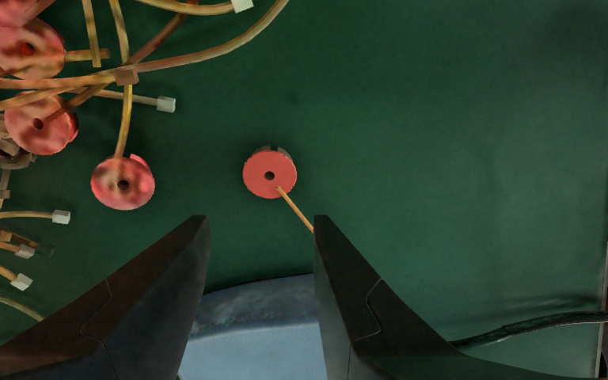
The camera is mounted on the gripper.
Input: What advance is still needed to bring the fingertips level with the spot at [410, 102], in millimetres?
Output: 41 millimeters
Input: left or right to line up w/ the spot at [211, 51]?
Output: left
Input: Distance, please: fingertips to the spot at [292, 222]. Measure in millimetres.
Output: 49 millimeters
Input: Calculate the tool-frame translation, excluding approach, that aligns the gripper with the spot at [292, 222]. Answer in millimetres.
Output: 7 millimeters to the right and 26 millimeters down
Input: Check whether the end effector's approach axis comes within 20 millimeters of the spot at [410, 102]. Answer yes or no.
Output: no
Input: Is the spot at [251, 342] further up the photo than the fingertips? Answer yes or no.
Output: no
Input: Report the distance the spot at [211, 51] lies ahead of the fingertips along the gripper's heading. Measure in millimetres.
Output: 22 millimeters
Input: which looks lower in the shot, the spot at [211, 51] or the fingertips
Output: the fingertips
